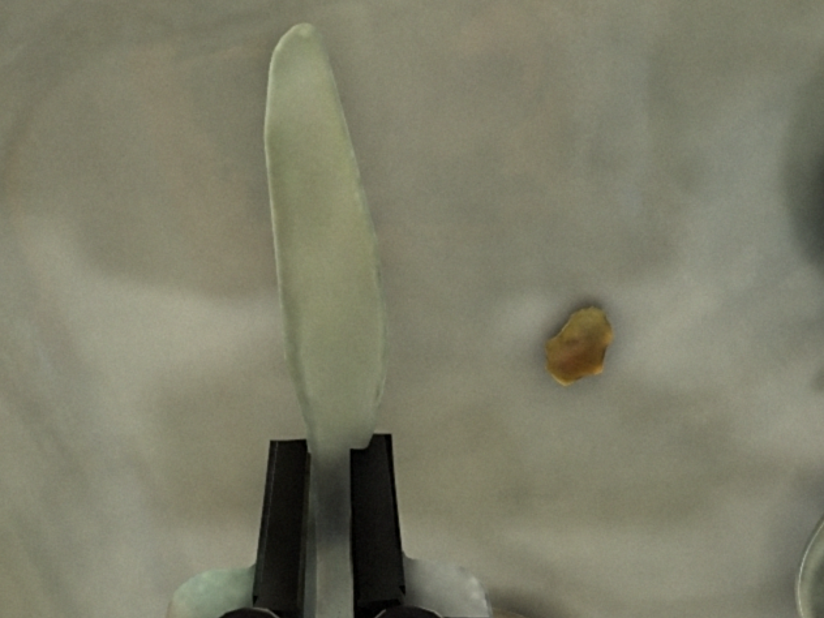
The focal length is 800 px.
the crumb horizontal offset from tool tip:
6cm right
fingertips to the crumb along approach axis:
5cm
